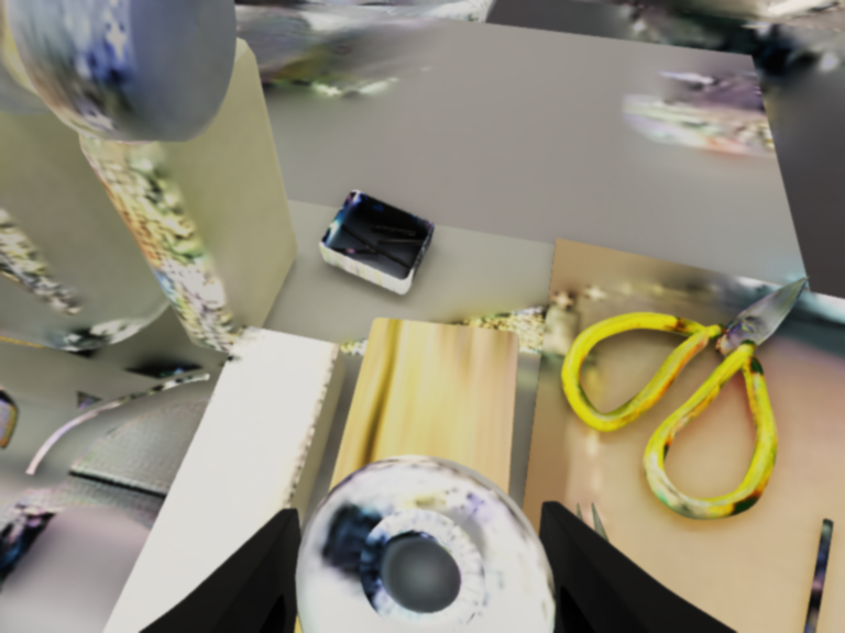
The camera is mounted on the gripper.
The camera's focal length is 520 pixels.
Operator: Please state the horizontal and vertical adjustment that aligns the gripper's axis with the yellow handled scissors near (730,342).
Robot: right by 16.8 cm, down by 3.8 cm
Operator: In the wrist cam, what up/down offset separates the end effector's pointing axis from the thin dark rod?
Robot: down by 9.5 cm
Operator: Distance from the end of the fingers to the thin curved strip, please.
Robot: 21.9 cm
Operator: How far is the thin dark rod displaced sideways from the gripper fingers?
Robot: right by 17.3 cm
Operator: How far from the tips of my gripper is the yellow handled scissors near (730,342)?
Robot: 24.0 cm
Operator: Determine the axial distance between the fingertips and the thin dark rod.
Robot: 8.4 cm
